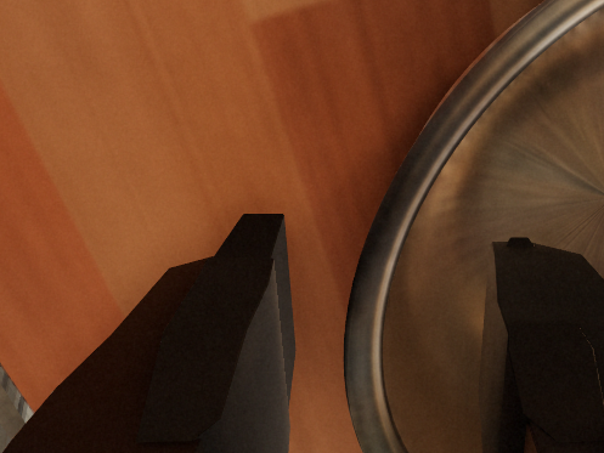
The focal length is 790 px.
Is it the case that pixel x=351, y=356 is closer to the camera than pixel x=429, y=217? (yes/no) Yes.
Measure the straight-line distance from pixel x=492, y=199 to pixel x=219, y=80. 4.3 cm.
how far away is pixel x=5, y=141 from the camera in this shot 10.0 cm.
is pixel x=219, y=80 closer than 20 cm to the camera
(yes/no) Yes.
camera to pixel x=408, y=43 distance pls 10.1 cm.
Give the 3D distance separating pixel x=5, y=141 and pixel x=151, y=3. 2.4 cm.
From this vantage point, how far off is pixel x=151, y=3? 9.4 cm.
